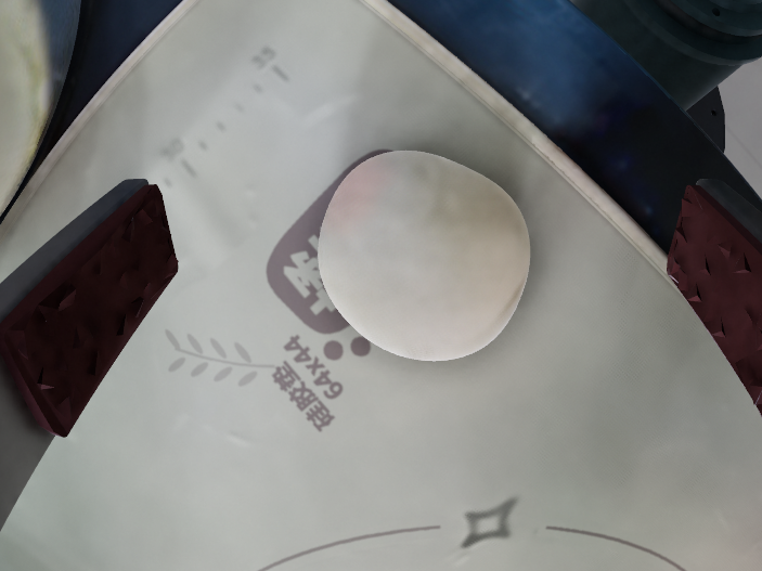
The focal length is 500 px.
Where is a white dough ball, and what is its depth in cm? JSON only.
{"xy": [423, 246], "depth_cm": 12.9}
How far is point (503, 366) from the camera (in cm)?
15.9
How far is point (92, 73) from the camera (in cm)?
17.7
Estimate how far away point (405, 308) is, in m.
0.13
